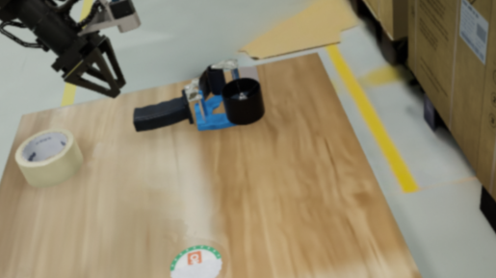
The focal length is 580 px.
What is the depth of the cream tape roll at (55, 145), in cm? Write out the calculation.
Actual size ≈ 9.8 cm
Edge pixels: (22, 171), (76, 144)
Apparent size = √((76 - 22)² + (171 - 144)²) = 60 px
Distance = focal length · actual size / apparent size = 580 · 9.8 / 60 = 94.7 cm
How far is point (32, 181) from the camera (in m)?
0.97
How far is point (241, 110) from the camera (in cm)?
97.1
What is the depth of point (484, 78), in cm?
147.1
